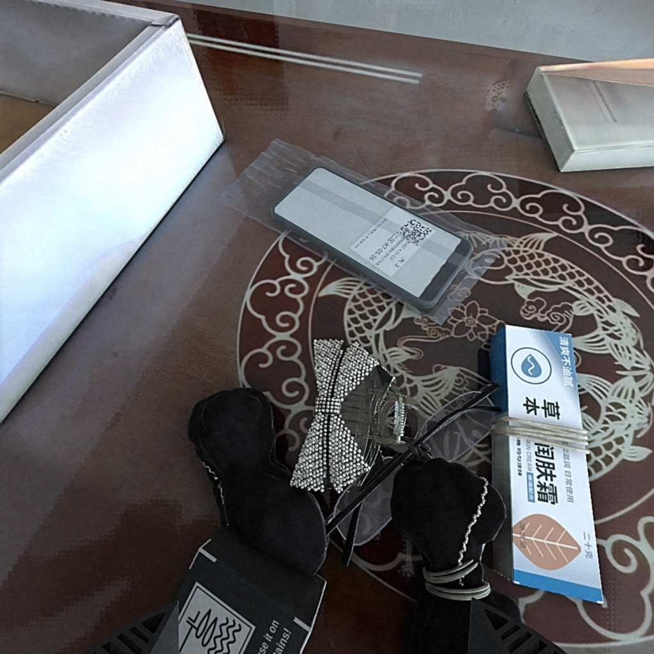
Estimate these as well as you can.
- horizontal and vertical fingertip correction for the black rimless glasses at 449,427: 3.2 inches right, 0.2 inches up
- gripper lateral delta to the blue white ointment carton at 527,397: 4.9 inches right
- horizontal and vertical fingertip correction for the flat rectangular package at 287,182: 1.4 inches left, 7.8 inches up
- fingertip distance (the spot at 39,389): 10.5 inches
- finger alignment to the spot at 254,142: 3.0 inches left, 10.1 inches up
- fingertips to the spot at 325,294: 8.0 inches
